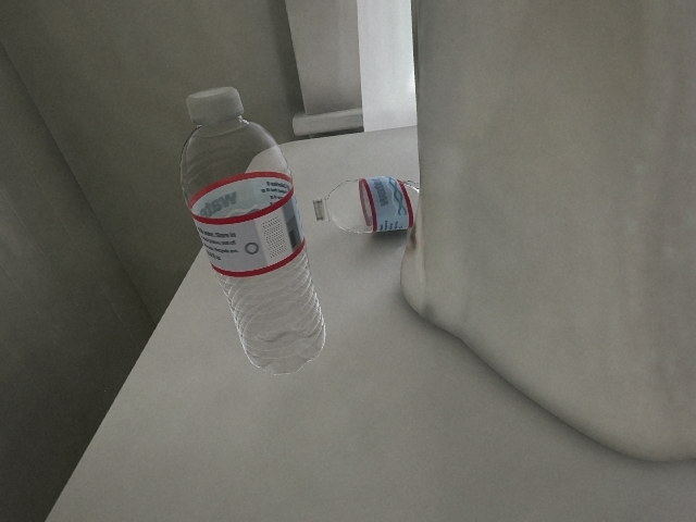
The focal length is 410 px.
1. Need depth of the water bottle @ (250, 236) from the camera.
Depth: 23.1 cm.
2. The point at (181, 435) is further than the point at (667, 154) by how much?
Around 8.7 cm, I think.
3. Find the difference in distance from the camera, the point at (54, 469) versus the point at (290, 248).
Around 53.3 cm deeper.
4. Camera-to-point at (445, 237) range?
The point at (445, 237) sits about 28.6 cm away.
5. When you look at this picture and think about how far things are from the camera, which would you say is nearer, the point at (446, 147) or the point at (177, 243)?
The point at (446, 147), I think.
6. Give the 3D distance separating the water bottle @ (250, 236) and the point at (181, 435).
It's about 15.0 cm.
